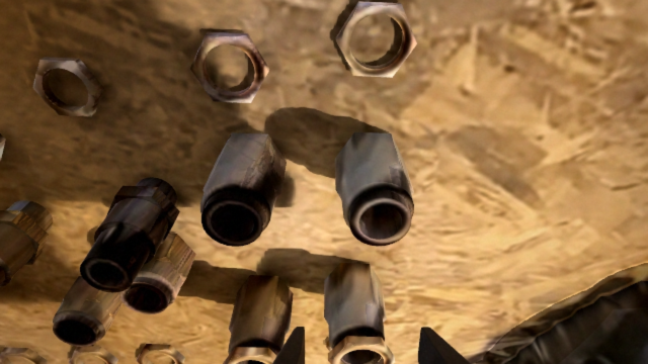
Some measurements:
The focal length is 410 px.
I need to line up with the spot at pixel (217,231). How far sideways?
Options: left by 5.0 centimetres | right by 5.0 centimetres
left by 5.0 centimetres
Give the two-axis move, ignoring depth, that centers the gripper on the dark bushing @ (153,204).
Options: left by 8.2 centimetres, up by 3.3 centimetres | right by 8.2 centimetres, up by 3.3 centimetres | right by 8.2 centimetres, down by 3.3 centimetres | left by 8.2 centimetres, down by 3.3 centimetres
left by 8.2 centimetres, up by 3.3 centimetres
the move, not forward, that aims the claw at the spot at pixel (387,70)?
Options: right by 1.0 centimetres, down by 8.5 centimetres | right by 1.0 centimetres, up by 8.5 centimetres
right by 1.0 centimetres, up by 8.5 centimetres
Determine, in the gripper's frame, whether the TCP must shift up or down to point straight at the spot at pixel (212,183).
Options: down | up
up
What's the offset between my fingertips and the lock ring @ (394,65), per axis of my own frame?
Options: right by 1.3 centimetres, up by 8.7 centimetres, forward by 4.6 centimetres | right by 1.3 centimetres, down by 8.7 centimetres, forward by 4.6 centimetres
right by 1.3 centimetres, up by 8.7 centimetres, forward by 4.6 centimetres
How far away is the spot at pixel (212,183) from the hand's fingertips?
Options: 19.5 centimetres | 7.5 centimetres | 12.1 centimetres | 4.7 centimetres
7.5 centimetres
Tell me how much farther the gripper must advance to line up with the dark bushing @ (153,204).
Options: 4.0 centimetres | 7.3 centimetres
4.0 centimetres
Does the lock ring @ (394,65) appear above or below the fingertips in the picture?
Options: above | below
above
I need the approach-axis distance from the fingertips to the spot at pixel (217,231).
1.7 centimetres
